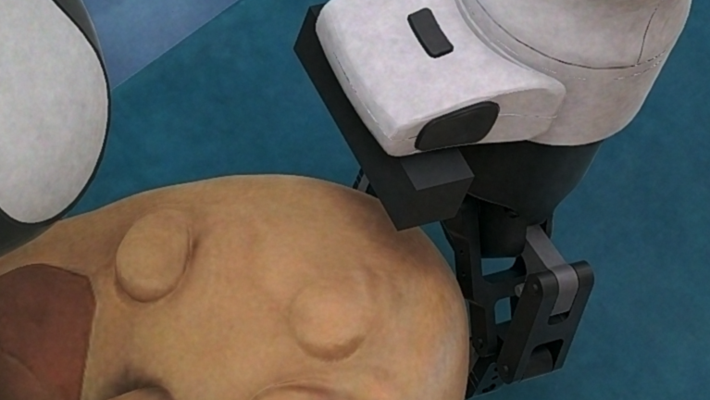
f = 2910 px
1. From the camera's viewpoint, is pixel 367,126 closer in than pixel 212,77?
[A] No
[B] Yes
B
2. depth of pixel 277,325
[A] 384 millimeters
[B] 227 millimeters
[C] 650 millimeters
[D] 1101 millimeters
D
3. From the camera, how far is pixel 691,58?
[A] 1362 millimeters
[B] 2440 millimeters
A
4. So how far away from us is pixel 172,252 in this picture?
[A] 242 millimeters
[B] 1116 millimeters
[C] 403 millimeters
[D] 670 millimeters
B
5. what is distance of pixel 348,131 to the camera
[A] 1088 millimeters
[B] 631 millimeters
A
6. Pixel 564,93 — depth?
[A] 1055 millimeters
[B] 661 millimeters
A
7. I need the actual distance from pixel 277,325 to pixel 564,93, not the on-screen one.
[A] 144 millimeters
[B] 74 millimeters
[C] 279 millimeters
A
